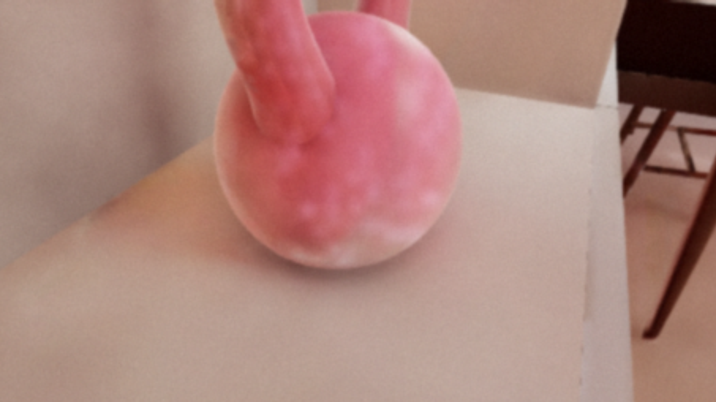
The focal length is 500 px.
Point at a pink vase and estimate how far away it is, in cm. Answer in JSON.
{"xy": [337, 97], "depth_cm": 19.5}
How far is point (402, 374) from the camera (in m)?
0.202
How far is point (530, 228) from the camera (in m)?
0.289
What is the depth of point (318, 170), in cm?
19.7
